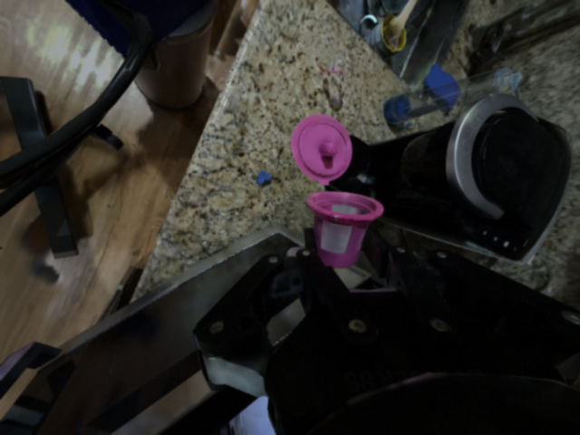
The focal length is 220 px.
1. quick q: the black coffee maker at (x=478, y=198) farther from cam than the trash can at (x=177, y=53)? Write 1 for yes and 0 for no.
0
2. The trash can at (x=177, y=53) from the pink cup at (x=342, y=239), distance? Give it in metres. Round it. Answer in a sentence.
My estimate is 0.71 m.
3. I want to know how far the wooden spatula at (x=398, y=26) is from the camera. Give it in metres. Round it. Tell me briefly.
About 0.58 m.
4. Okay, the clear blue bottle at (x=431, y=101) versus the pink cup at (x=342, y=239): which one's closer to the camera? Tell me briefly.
Should be the pink cup.
